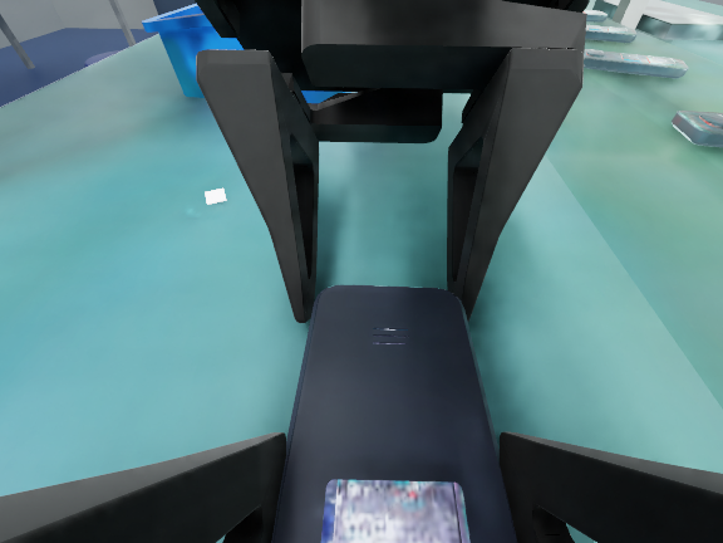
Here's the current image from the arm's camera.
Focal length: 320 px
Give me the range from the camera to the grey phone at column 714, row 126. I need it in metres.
It's roughly 0.236 metres from the lens.
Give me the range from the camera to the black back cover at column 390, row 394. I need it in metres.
It's roughly 0.079 metres from the lens.
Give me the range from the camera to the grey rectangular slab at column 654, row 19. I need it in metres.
It's roughly 0.544 metres from the lens.
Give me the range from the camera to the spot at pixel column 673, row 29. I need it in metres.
It's roughly 0.514 metres from the lens.
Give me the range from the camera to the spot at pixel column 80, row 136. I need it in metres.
It's roughly 0.239 metres from the lens.
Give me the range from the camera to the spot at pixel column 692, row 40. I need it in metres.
It's roughly 0.521 metres from the lens.
